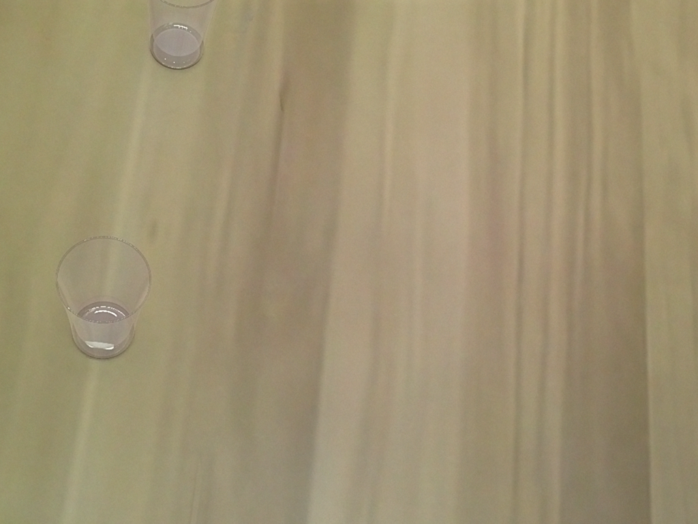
the surface at [679, 80] z-depth (centimetres): 57.8
farther item, the surface at [509, 11] vs the surface at [116, 224]: surface at [509, 11]
distance from the surface at [509, 11] to the surface at [309, 32] (centimetres): 10.0
the clear shot glass at pixel [97, 293] to the surface at [116, 224] straight line (centimetres): 3.9
